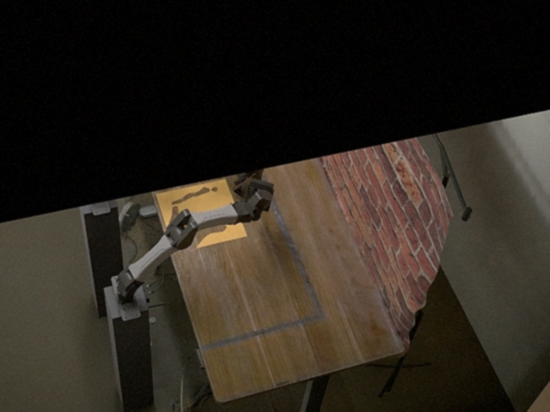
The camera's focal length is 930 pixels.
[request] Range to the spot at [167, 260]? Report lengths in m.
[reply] 4.66m from the camera.
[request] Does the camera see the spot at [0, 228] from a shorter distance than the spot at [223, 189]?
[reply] No
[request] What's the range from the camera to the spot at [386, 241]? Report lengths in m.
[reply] The spot at [386, 241] sits about 3.50m away.
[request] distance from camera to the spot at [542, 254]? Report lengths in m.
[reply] Roughly 3.79m.
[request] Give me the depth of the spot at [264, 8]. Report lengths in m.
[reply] About 2.21m from the camera.
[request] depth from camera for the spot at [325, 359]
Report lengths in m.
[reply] About 3.45m.
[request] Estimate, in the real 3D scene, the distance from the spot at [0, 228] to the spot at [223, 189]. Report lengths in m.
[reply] Best guess: 1.45m.
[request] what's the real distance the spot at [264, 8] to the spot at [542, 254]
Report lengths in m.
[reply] About 2.05m, straight-line.
